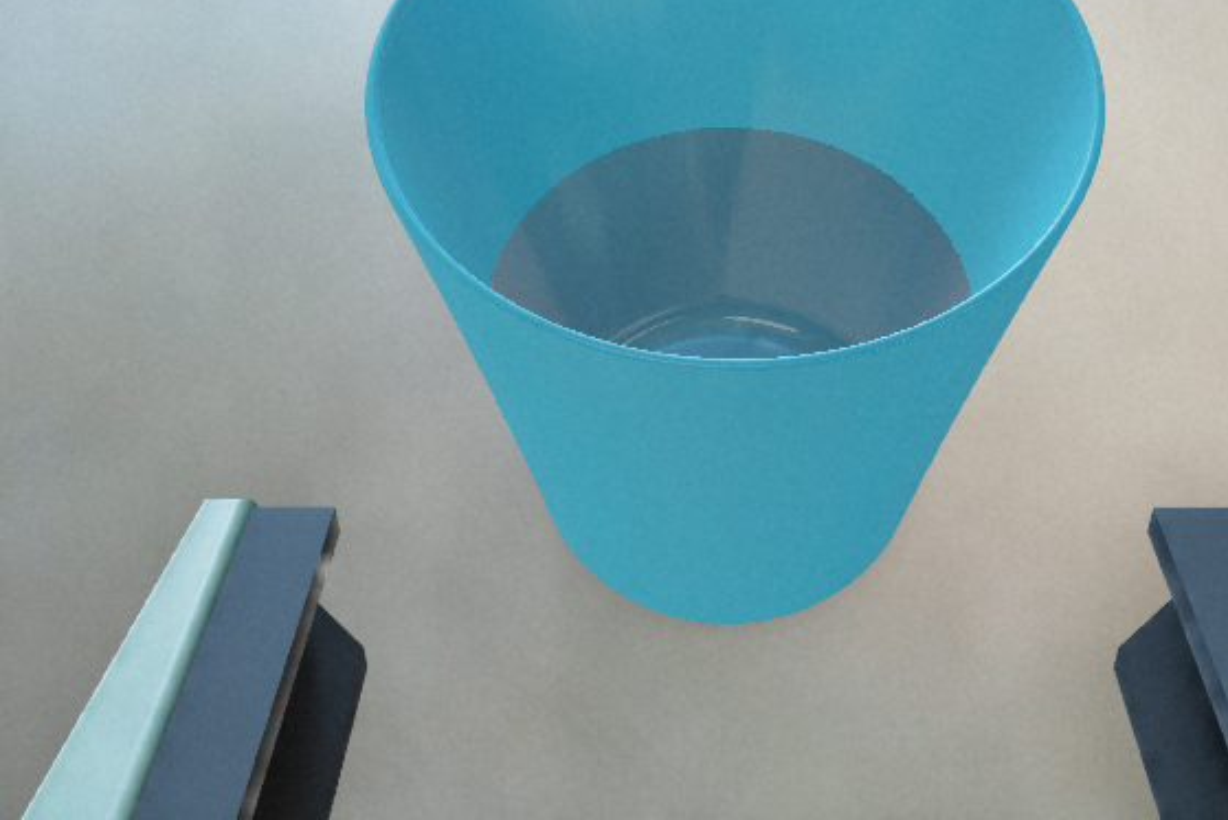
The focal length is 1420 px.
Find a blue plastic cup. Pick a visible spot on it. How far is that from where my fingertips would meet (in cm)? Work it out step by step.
Where the fingertips would meet: at (739, 500), depth ≈ 14.6 cm
Blue plastic cup: at (748, 174), depth ≈ 19.9 cm
Forward = object depth − fingertip depth = 19.9 − 14.6 = 5.3 cm
Right of the fingertips ≈ 0.3 cm
Down from the fingertips ≈ -4.1 cm
Straight-line distance = √(forward² + right² + down²) = √(5.3² + 0.3² + (-4.1)²) = 6.7 cm
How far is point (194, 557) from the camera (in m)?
0.123
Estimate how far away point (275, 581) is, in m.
0.121
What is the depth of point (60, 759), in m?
0.105
